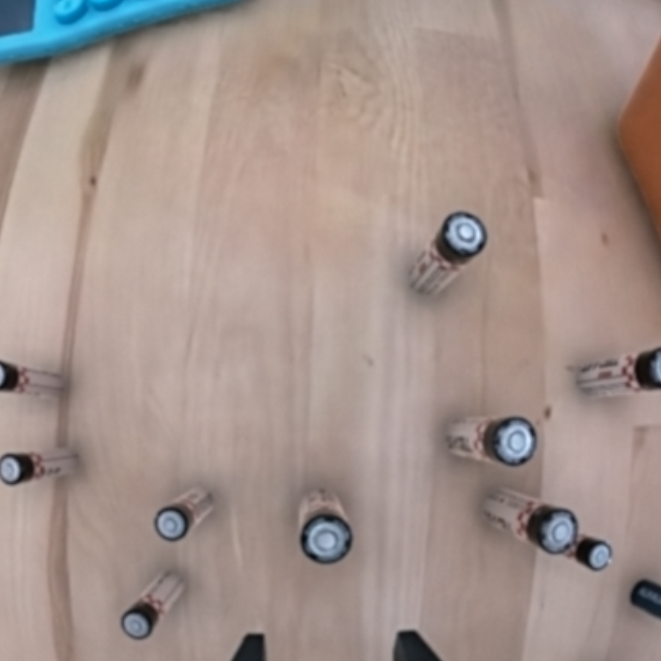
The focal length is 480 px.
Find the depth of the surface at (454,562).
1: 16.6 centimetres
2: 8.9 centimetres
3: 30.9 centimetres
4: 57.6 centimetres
1

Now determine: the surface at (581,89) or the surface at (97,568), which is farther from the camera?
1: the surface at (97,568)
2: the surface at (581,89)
2

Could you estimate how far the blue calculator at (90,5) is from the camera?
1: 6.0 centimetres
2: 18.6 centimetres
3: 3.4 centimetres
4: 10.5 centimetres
2

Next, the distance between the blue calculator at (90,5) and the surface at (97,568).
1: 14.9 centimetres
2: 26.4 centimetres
2

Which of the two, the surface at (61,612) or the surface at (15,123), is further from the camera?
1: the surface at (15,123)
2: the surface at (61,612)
1

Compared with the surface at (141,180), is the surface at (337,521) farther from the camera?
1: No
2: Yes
1

